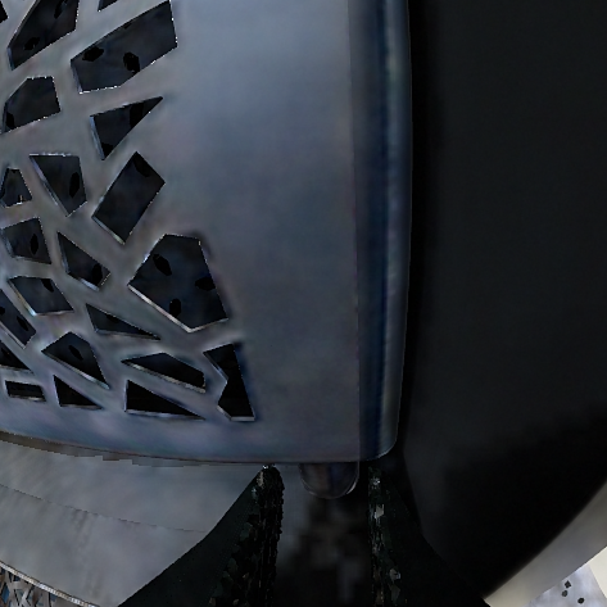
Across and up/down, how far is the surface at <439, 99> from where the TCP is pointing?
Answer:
You'd go 2.5 centimetres right and 9.9 centimetres up.
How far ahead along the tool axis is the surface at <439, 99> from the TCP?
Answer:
0.6 centimetres more.
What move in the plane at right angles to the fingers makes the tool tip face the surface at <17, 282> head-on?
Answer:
Correction is 10.7 centimetres left and 6.1 centimetres up.
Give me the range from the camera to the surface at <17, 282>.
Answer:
About 8.0 centimetres.
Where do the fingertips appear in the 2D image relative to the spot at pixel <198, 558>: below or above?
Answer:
In the 2D image, the fingertips are above the spot at pixel <198, 558>.
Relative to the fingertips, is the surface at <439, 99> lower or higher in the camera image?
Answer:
In the camera image, the surface at <439, 99> appears higher than the fingertips.
